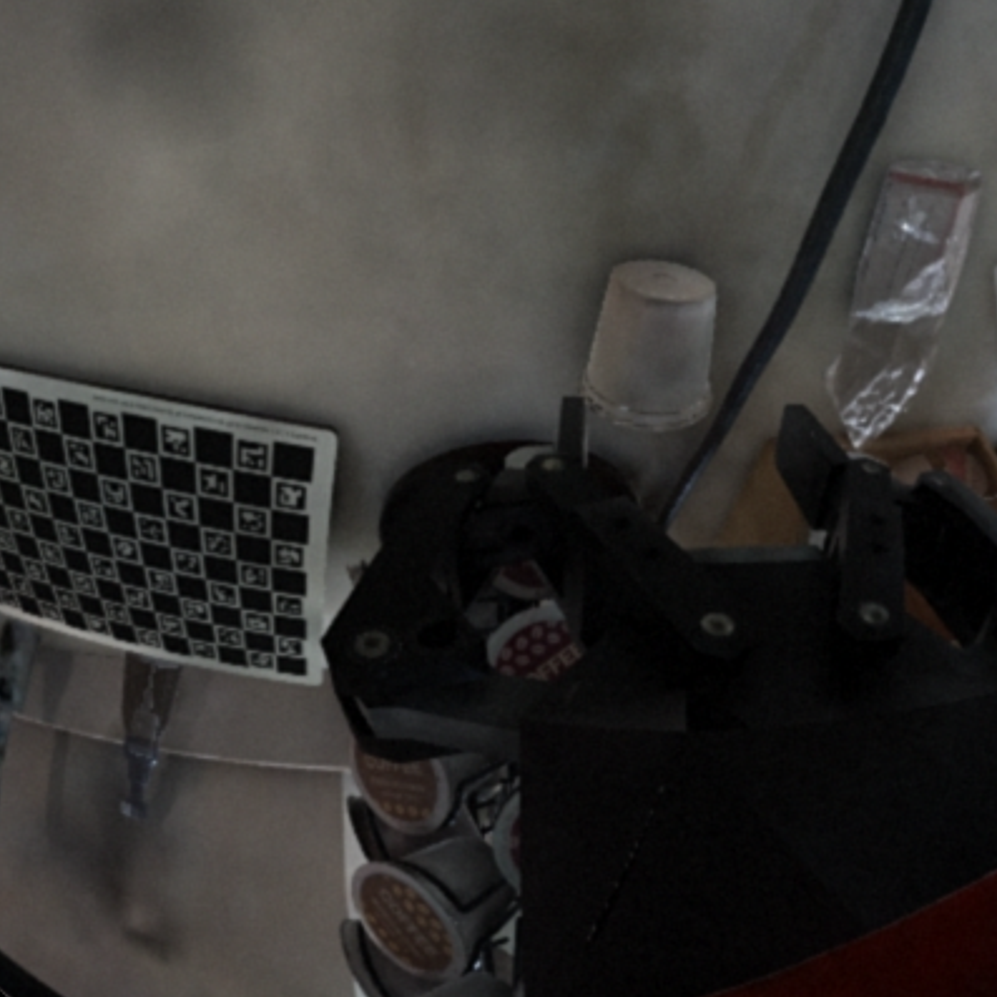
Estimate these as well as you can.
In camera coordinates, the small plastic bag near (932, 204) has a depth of 169 millimetres.
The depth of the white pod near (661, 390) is 182 millimetres.
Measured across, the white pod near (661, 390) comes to 40 millimetres.
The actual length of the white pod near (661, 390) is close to 59 millimetres.
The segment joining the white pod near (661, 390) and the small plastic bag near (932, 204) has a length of 129 millimetres.
